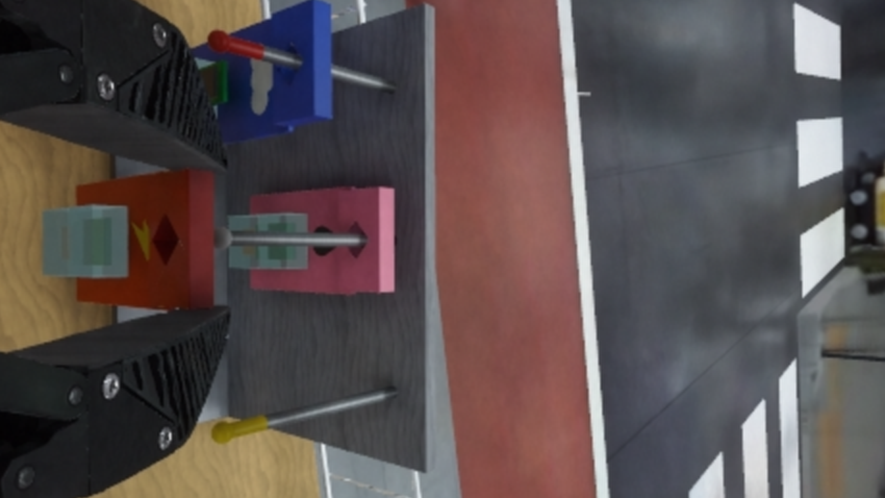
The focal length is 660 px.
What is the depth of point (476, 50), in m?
2.05
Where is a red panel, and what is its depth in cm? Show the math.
Pixel: (145, 254)
Opposite edges: (127, 177), (127, 307)
Size in the image = 307 - 177 = 130 px
Real size ≈ 4.4 cm
Distance from the camera = focal length * real size / size in the image = 660 * 4.4 / 130 = 22.3 cm
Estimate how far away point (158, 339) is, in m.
0.15
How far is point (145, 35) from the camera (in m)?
0.14
